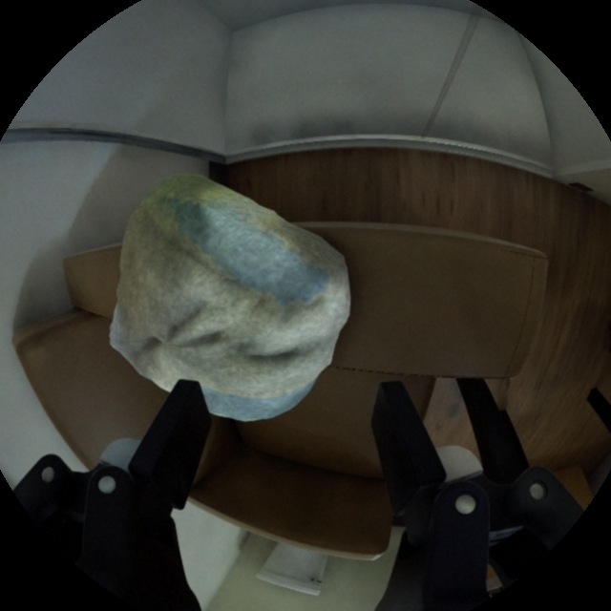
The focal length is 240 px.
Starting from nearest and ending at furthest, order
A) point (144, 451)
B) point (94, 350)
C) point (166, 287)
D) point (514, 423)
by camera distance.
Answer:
1. point (144, 451)
2. point (166, 287)
3. point (94, 350)
4. point (514, 423)

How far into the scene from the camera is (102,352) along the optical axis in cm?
30.6

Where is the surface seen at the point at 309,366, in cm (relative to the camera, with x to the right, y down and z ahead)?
(0.2, 3.2, 12.3)

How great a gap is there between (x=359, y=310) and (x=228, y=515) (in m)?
0.66

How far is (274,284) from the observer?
0.339 ft

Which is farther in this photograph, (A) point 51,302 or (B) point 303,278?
(A) point 51,302

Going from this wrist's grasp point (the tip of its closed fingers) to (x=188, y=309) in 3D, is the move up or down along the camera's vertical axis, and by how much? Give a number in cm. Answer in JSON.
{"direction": "up", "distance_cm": 3.0}

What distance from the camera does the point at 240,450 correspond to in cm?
66.0

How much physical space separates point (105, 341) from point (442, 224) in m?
0.96

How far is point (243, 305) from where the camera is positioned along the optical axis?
0.11 meters

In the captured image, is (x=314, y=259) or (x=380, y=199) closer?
(x=314, y=259)

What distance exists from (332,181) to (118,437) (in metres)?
0.95

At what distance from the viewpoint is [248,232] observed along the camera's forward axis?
10.0 cm

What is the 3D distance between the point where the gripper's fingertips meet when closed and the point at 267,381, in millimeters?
41

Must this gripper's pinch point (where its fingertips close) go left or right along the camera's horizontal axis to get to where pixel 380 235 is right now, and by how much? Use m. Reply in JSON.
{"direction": "right", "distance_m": 0.049}

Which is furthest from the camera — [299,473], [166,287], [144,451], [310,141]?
[310,141]

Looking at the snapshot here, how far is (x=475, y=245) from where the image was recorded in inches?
4.51

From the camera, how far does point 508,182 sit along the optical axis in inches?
21.60

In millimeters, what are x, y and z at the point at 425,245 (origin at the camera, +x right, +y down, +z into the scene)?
(70, -35, 124)

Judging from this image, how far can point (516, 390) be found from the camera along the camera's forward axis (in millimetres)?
761

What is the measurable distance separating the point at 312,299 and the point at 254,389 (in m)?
0.06

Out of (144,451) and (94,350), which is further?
(94,350)

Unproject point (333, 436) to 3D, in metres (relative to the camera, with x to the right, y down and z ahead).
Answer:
(0.066, 0.310, 0.504)

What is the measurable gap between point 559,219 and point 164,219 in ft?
3.81

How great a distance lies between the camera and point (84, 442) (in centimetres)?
26.2

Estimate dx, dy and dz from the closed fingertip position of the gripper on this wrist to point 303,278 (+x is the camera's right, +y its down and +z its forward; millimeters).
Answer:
(4, -44, 27)

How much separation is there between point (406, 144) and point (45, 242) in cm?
102.0
